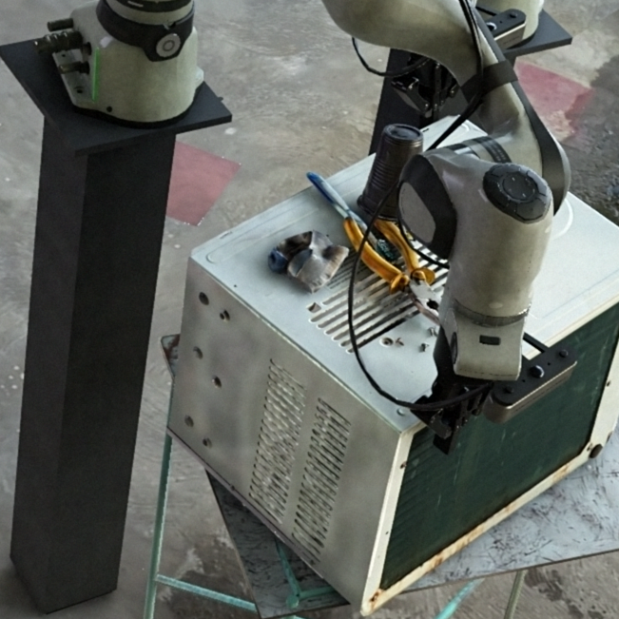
Query: For my depth test, please say which of the point at 161,280 and the point at 371,69 is the farther object.
A: the point at 161,280 B: the point at 371,69
Result: A
Query: Where along the depth axis is the yellow handled pliers located at 407,284, counting from the camera?
A: 2.30 meters B: 3.92 meters
Result: A
Query: how about the point at 98,411, is it farther than 6.7 meters from the camera
A: Yes B: No
Result: B
Query: Distance from camera to the point at 241,214 minus distance to the point at 384,427: what is it?
A: 6.63 meters B: 1.96 meters C: 4.41 meters D: 2.94 meters
Result: B
